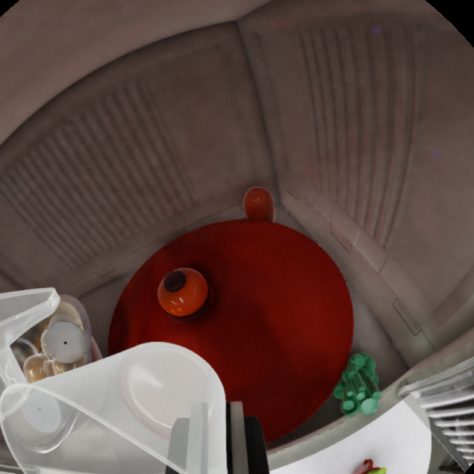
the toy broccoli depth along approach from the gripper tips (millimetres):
26
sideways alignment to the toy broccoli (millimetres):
86 right
